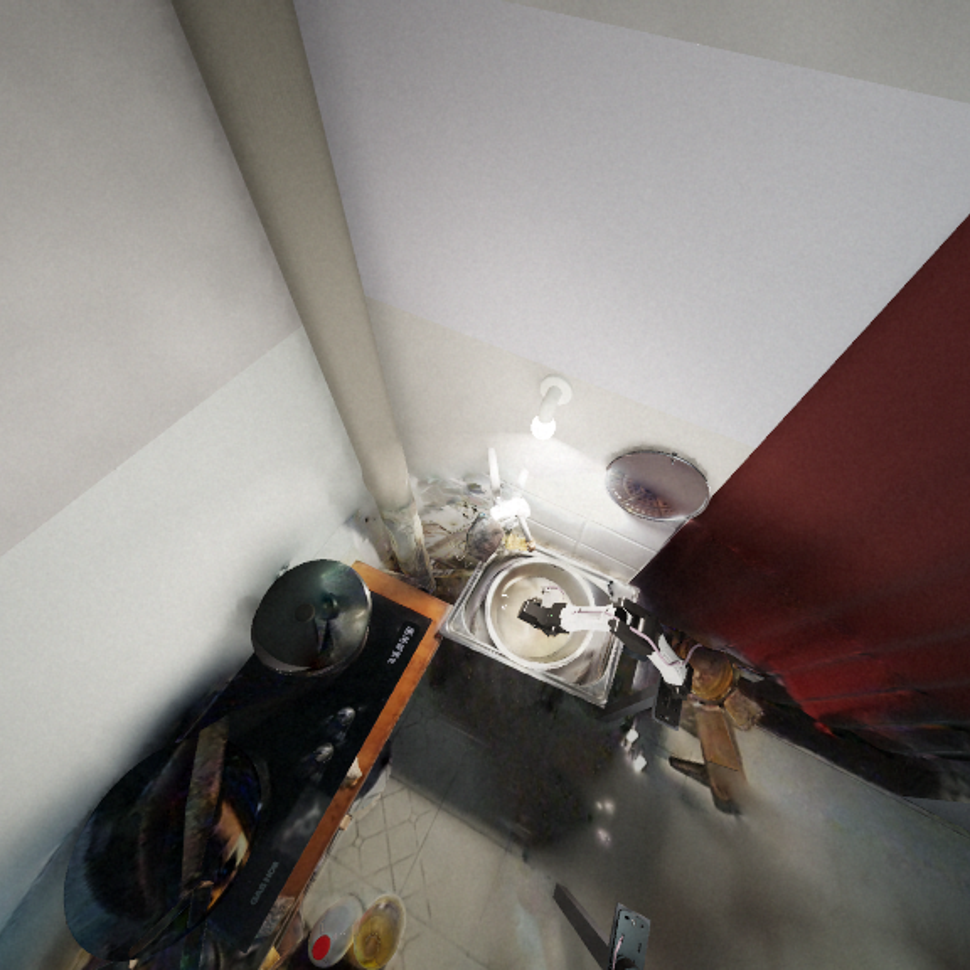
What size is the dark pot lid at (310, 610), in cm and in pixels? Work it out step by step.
Actual size ≈ 26.7 cm
Edge pixels: (282, 574), (347, 658)
Apparent size = √((347 − 282)² + (658 − 574)²) = 106 px
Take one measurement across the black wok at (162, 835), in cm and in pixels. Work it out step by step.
Actual size ≈ 32.9 cm
Edge pixels: (97, 806), (240, 870)
Apparent size = √((240 − 97)² + (870 − 806)²) = 157 px
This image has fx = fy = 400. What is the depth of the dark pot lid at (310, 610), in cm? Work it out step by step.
Depth = focal length × actual size / apparent size = 400 × 26.7 / 106 = 100.8 cm
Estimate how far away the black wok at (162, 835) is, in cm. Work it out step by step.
Depth = focal length × actual size / apparent size = 400 × 32.9 / 157 = 83.8 cm
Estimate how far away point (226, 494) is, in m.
0.843
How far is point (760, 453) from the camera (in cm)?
78.0
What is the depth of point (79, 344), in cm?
53.3
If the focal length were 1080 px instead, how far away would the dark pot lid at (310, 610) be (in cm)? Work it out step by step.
Depth = focal length × actual size / apparent size = 1080 × 26.7 / 106 = 272.0 cm
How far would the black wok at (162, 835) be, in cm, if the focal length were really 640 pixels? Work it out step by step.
Depth = focal length × actual size / apparent size = 640 × 32.9 / 157 = 134.1 cm
